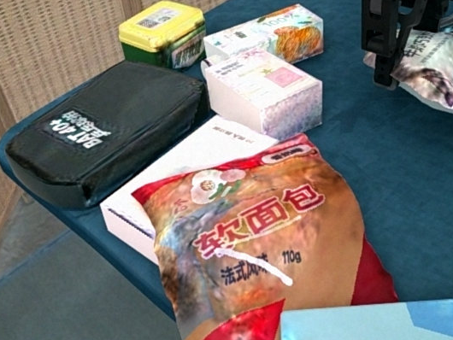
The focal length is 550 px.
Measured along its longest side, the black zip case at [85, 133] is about 20.8 cm.
